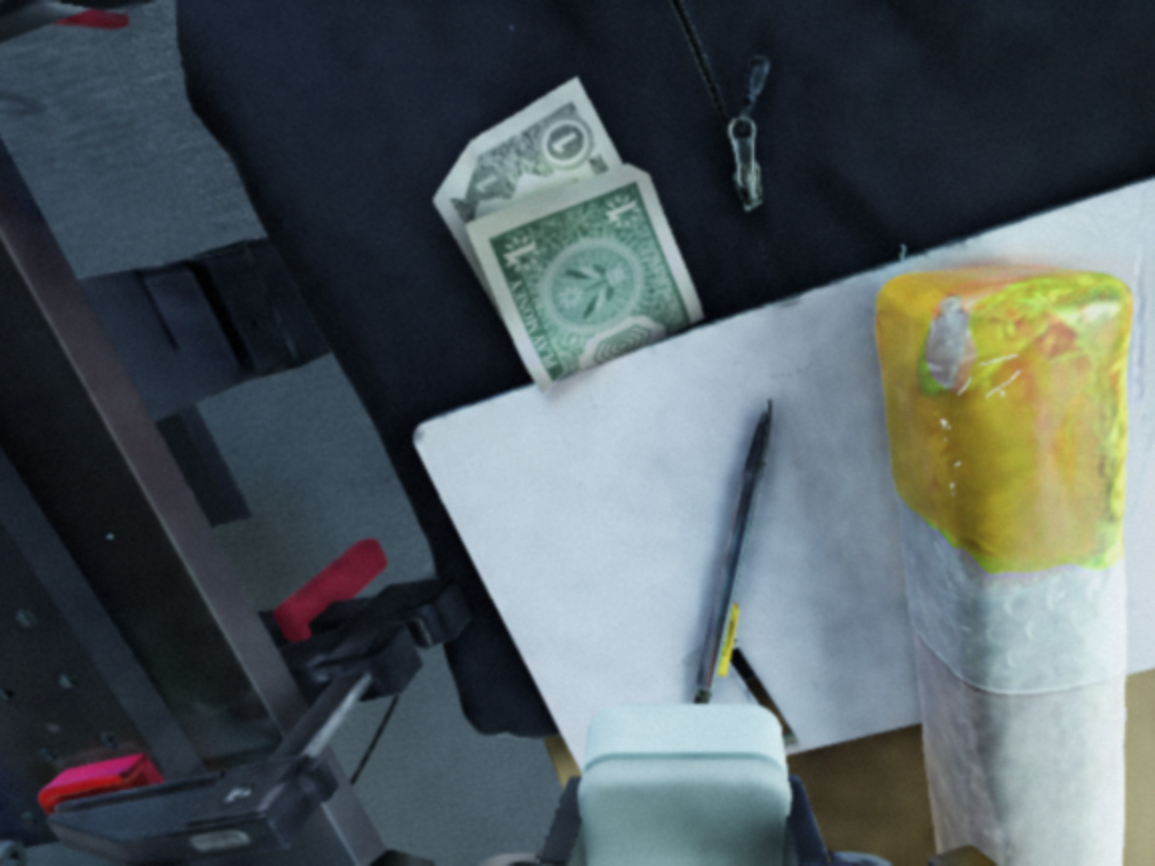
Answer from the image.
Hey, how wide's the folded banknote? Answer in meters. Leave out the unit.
0.071
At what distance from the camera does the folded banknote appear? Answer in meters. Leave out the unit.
0.252
